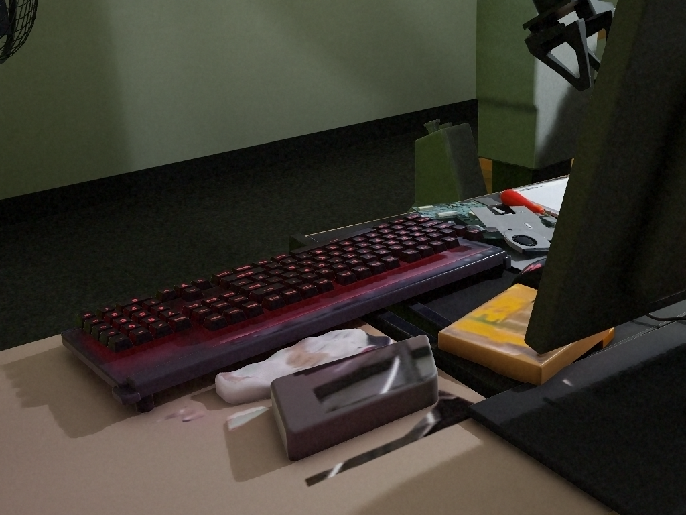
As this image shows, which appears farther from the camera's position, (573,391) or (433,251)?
(433,251)

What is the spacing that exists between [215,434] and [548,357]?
280 millimetres

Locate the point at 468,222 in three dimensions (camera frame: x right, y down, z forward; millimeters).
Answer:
(156, -43, 1026)

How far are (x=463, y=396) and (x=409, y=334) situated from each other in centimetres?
11.0

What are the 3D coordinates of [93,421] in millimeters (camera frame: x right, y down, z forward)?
(-204, 134, 674)

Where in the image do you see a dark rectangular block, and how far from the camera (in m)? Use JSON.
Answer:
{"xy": [303, 425], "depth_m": 0.607}

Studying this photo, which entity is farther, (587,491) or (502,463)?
(502,463)

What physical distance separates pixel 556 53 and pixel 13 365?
114.7 cm

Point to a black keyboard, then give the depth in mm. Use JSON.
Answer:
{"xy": [143, 331], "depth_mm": 726}

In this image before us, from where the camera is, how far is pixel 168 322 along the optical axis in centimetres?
75.2

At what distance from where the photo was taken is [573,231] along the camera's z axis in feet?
1.799

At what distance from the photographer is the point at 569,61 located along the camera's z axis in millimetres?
1568

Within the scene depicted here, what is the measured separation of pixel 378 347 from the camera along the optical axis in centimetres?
73.2

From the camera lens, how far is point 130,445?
64.0 centimetres

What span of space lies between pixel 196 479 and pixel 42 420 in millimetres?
166

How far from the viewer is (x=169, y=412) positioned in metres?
0.682

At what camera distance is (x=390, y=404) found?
25.41 inches

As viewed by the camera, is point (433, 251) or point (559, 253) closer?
point (559, 253)

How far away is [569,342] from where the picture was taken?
61.2 centimetres
